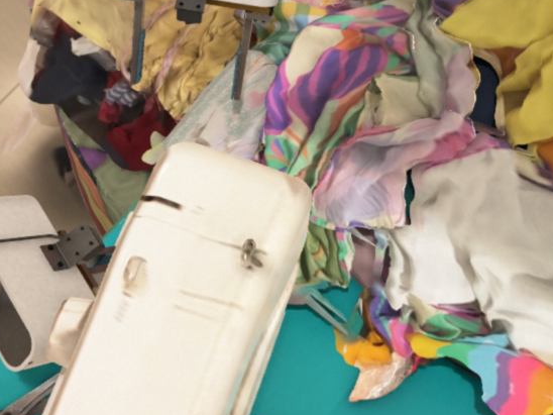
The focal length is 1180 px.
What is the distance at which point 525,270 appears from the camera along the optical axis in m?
1.139

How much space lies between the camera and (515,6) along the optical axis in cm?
121.3

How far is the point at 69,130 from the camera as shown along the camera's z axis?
1949 mm

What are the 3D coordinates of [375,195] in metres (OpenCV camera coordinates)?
(0.099, -0.012, 1.174)

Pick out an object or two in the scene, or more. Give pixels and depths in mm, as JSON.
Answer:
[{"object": "white sewing machine", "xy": [186, 356], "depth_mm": 887}, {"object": "multicoloured patterned cloth", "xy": [374, 117], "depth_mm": 1207}, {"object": "rainbow cloth", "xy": [521, 391], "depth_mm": 1095}]

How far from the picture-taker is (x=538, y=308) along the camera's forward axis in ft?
3.690

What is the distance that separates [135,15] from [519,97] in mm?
386

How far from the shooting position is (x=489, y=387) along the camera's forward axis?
1.097m

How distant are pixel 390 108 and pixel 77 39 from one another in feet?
2.582

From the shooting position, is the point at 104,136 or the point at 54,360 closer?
the point at 54,360

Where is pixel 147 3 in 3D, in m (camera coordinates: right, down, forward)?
(-0.183, -0.289, 1.671)

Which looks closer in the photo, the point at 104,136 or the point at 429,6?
the point at 429,6

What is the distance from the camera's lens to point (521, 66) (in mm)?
1175

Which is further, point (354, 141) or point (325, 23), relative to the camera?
point (325, 23)

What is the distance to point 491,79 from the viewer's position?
123.6cm

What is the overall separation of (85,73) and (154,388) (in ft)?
3.588

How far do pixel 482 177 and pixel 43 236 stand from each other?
1.402ft

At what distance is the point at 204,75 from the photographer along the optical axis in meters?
1.600
